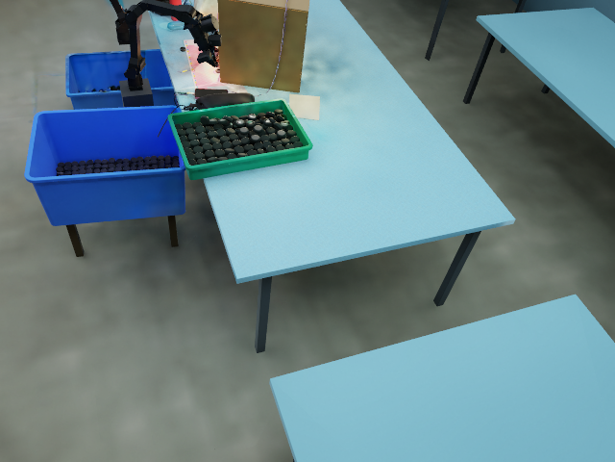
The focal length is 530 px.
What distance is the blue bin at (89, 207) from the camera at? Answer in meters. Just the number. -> 2.34
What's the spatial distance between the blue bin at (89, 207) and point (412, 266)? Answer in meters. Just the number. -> 1.66
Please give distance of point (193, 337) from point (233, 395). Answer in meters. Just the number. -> 0.34
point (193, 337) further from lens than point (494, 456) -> yes
